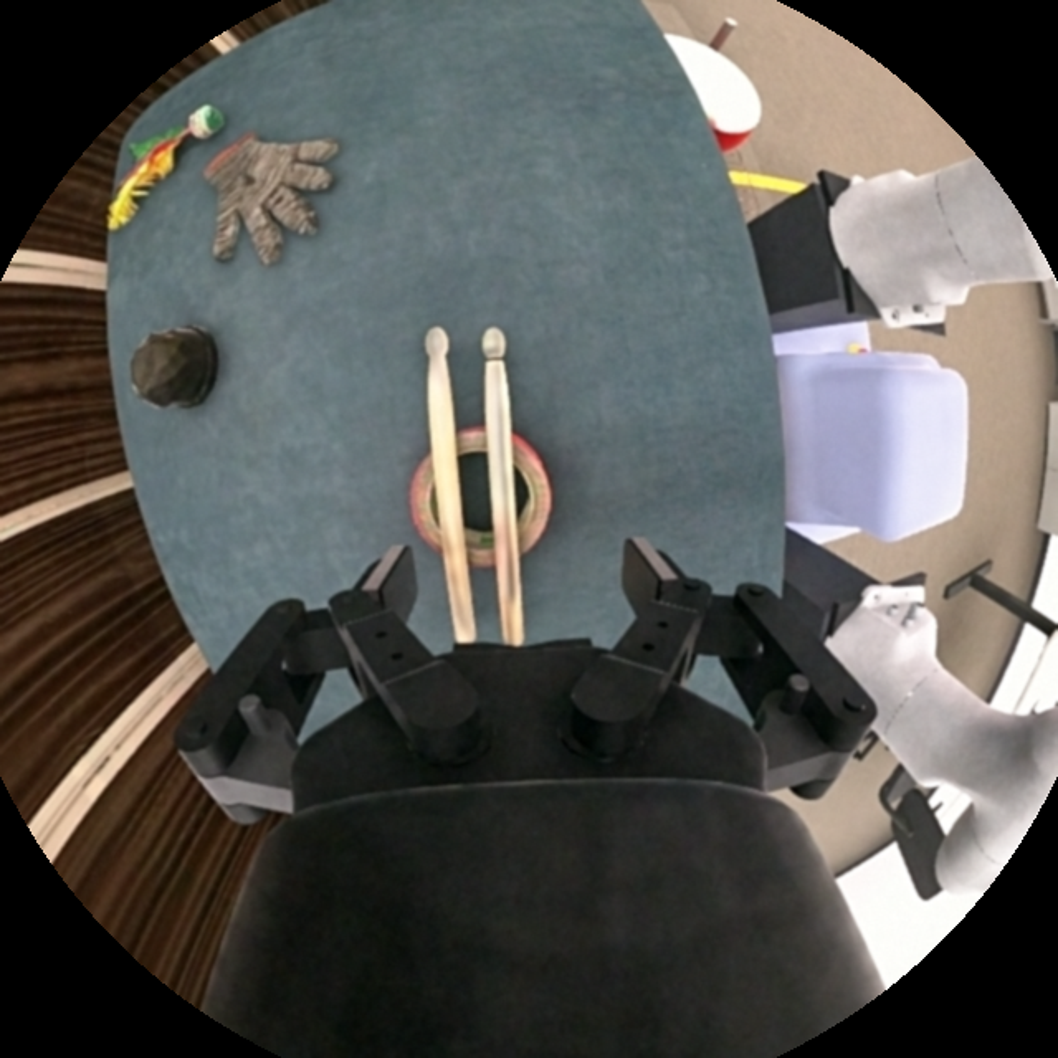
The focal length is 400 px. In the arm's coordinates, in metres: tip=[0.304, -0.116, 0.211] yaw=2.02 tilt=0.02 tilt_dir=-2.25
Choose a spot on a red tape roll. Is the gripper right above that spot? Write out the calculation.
Red tape roll: at (534, 478)
Where the gripper would land: (517, 473)
Error right in the image ≈ 0.012 m
Error up in the image ≈ 0.004 m
Image right, in the arm's axes = (cos(yaw), sin(yaw)) = (cos(2.02), sin(2.02)) = (-0.434, 0.901)
Image up, in the arm's axes = (-sin(yaw), cos(yaw)) = (-0.901, -0.434)
Move = error right · image right + error up · image up = 0.012 · (-0.434, 0.901) + 0.004 · (-0.901, -0.434) = (-0.009, 0.009) m
New position = tip + move = (0.304, -0.116) + (-0.009, 0.009) = (0.295, -0.107) m
Length of the move = √((-0.009)² + 0.009²) = 0.013 m
Lined up (within 0.02 m)? 0.013 < 0.02, so yes
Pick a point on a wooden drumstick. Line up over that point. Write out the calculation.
Wooden drumstick: at (460, 584)
Where the gripper would land: (517, 473)
Error right in the image ≈ -0.045 m
Error up in the image ≈ -0.071 m
Image right, in the arm's axes = (cos(yaw), sin(yaw)) = (cos(2.02), sin(2.02)) = (-0.434, 0.901)
Image up, in the arm's axes = (-sin(yaw), cos(yaw)) = (-0.901, -0.434)
Move = error right · image right + error up · image up = -0.045 · (-0.434, 0.901) + (-0.071) · (-0.901, -0.434) = (0.084, -0.010) m
New position = tip + move = (0.304, -0.116) + (0.084, -0.010) = (0.388, -0.126) m
Length of the move = √(0.084² + (-0.010)²) = 0.085 m
Already lined up (within 0.02 m)? 0.085 ≥ 0.02, so no
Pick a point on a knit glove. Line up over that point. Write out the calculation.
Knit glove: at (250, 167)
Where the gripper would land: (517, 473)
Error right in the image ≈ -0.252 m
Error up in the image ≈ 0.329 m
Image right, in the arm's axes = (cos(yaw), sin(yaw)) = (cos(2.02), sin(2.02)) = (-0.434, 0.901)
Image up, in the arm's axes = (-sin(yaw), cos(yaw)) = (-0.901, -0.434)
Move = error right · image right + error up · image up = -0.252 · (-0.434, 0.901) + 0.329 · (-0.901, -0.434) = (-0.187, -0.370) m
New position = tip + move = (0.304, -0.116) + (-0.187, -0.370) = (0.117, -0.486) m
Length of the move = √((-0.187)² + (-0.370)²) = 0.415 m
Already lined up (within 0.02 m)? 0.415 ≥ 0.02, so no
